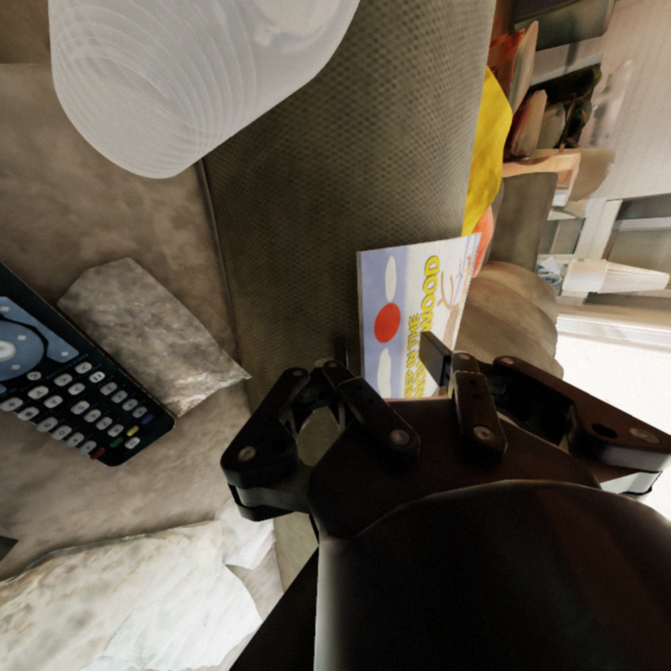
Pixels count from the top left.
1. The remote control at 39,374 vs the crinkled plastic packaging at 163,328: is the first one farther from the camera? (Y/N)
N
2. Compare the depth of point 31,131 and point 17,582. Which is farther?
Point 17,582
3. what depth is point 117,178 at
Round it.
Approximately 0.15 m
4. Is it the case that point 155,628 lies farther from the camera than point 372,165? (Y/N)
Y
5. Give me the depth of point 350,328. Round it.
Approximately 0.17 m
